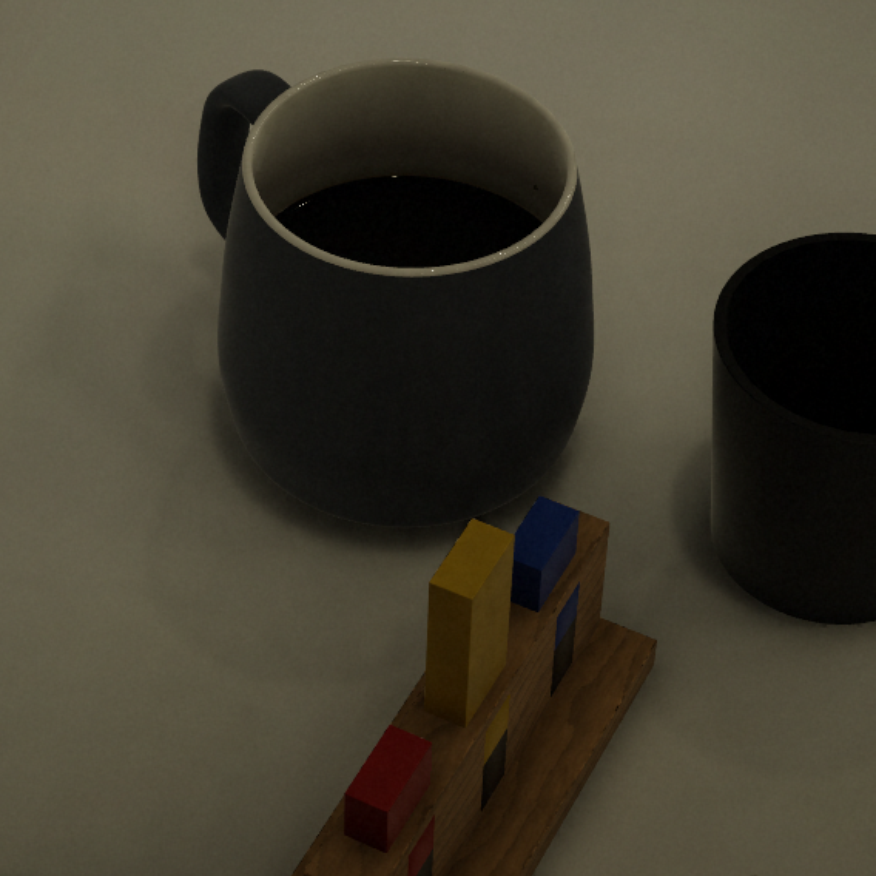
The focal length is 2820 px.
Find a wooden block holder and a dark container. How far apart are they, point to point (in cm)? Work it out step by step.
Wooden block holder: pixel (546, 663), depth ~ 63.0 cm
Dark container: pixel (836, 333), depth ~ 69.3 cm
Offset in the image plane ~ 10.4 cm
Depth offset = 69.3 - 63.0 = 6.3 cm
Straight-line distance = sqrt(offset in the image plane**2 + depth offset**2) = sqrt(10.4**2 + 6.3**2) = 12.2 cm
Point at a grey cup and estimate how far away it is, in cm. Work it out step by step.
Pixel: (435, 241)
Edge pixels: (376, 58), (428, 525)
Span in pixels = sqrt((428 - 376)**2 + (525 - 58)**2) = 470 px
Actual span ~ 11.5 cm
Distance from the camera = focal length * actual span / span in pixels = 2820 * 11.5 / 470 = 69.0 cm
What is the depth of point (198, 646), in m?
0.670
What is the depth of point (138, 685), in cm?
66.2
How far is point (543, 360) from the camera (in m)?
0.666
